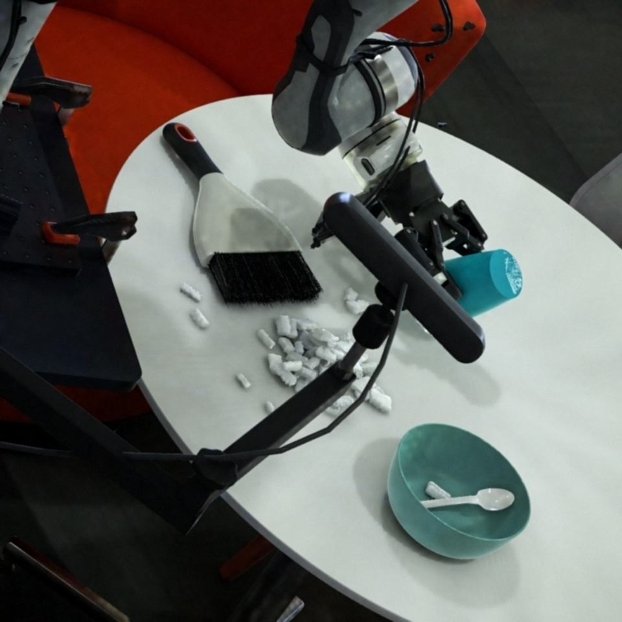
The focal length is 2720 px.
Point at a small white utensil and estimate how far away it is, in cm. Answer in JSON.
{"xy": [492, 503], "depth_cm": 310.2}
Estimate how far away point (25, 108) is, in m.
3.032
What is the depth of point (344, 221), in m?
2.138
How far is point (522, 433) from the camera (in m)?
3.285
